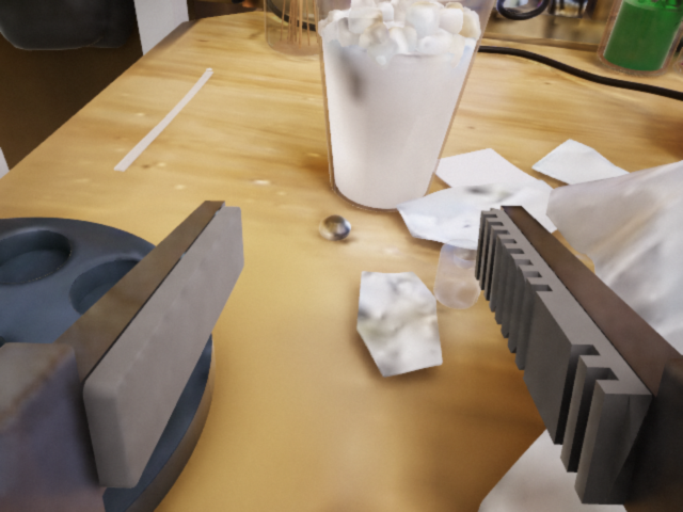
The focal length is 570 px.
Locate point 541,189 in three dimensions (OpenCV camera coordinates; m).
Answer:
(0.118, -0.039, 0.334)

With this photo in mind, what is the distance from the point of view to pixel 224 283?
3.42 inches

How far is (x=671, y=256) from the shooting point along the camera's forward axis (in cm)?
17.1

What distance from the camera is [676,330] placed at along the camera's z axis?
159mm

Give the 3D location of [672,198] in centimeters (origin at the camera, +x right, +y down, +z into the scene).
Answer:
(10.9, -1.9, 18.6)

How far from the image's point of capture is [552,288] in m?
0.067

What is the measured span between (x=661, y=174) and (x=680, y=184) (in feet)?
0.079

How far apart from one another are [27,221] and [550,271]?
0.897 ft

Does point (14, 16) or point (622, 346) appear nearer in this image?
point (622, 346)

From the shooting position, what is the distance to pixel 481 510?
0.580 ft

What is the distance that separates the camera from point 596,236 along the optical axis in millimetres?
225

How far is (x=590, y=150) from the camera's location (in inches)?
15.02

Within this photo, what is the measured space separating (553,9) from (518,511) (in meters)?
0.528

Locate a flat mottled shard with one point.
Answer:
(403, 299)

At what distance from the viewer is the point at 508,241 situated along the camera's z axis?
82 mm

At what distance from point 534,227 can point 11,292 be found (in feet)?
0.748

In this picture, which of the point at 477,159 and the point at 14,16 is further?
the point at 14,16

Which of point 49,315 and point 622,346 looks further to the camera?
point 49,315

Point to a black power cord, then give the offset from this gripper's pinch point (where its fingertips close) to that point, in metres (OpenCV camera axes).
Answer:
(570, 68), offset (0.197, -0.161, 0.396)

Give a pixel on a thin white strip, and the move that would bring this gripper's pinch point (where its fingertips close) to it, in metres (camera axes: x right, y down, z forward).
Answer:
(164,122), offset (-0.127, -0.091, 0.296)
